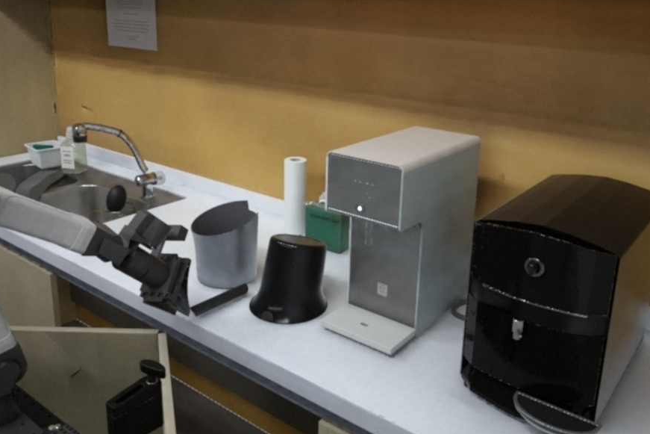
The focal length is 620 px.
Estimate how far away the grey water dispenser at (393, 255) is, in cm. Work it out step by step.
Actual span ≈ 46.7 cm
Endpoints: (385, 354), (405, 129)
Span in the image = √((405 − 385)² + (354 − 129)²) = 226 px
Distance = focal length × actual span ÷ span in the image = 620 × 46.7 ÷ 226 = 128.1 cm
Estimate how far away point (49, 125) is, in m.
2.658
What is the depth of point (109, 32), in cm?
233.1
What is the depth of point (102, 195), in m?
2.208
